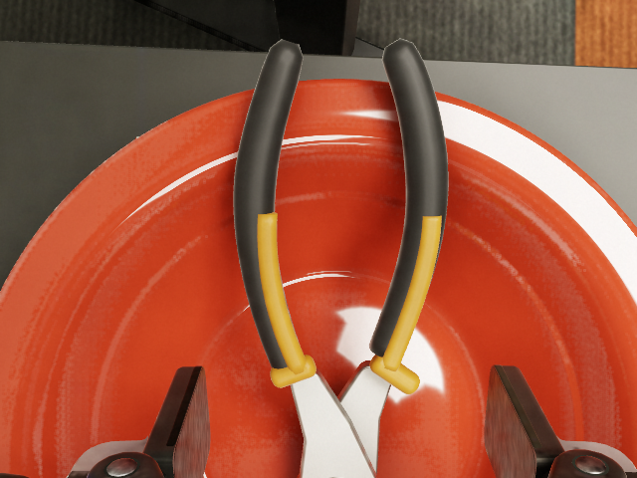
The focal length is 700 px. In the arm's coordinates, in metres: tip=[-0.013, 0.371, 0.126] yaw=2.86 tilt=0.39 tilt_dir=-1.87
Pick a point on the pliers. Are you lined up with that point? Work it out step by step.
Pliers: at (336, 442)
Spot straight below the gripper: (338, 373)
Error right in the picture ≈ -0.001 m
Error up in the picture ≈ -0.016 m
Picture right, in the arm's axes = (cos(yaw), sin(yaw)) = (cos(2.86), sin(2.86)) = (-0.961, 0.278)
Picture up, in the arm's axes = (-sin(yaw), cos(yaw)) = (-0.278, -0.961)
Move = error right × picture right + error up × picture up = -0.001 × (-0.961, 0.278) + (-0.016) × (-0.278, -0.961) = (0.005, 0.015) m
Goal = tip + move = (-0.013, 0.371) + (0.005, 0.015) = (-0.008, 0.386) m
Length of the move = √(0.005² + 0.015²) = 0.016 m
Lined up (within 0.02 m)? 0.016 < 0.02, so yes
